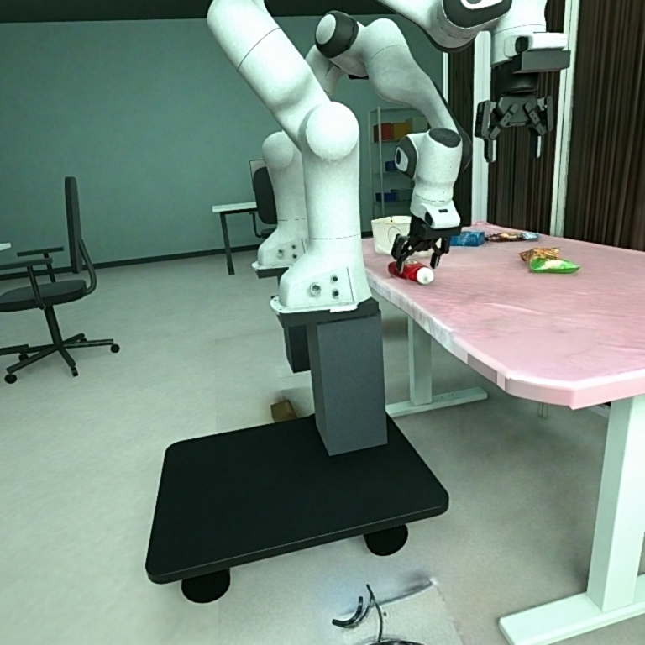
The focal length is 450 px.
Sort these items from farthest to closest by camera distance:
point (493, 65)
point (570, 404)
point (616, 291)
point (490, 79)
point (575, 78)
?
point (490, 79)
point (575, 78)
point (616, 291)
point (493, 65)
point (570, 404)

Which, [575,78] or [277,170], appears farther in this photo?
[575,78]

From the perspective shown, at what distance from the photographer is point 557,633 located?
0.971m

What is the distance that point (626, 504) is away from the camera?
0.914 m

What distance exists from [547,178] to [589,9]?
49.7 centimetres

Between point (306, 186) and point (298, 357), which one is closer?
point (306, 186)

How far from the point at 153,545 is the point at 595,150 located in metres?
1.709

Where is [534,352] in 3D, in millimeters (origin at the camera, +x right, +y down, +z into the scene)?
(319, 45, 680)

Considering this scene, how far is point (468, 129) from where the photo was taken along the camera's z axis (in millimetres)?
2335

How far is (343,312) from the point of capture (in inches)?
36.20

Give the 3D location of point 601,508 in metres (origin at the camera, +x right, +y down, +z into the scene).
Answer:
(0.590, 0.393, 0.956)

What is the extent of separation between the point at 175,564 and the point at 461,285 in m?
0.941

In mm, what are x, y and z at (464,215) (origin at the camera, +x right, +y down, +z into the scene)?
(782, -588, 2486)

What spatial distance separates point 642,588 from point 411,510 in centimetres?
54.3

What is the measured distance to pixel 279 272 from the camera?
137.4 cm

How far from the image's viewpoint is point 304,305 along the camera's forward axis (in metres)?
0.930

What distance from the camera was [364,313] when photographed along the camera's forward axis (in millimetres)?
931

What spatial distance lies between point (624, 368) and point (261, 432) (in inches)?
47.13

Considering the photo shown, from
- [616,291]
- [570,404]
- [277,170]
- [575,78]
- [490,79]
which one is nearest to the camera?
[570,404]

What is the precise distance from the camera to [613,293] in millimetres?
916

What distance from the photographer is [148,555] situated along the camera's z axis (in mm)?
1093

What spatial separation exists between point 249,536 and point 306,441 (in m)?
0.423

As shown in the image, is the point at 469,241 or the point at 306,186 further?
the point at 469,241
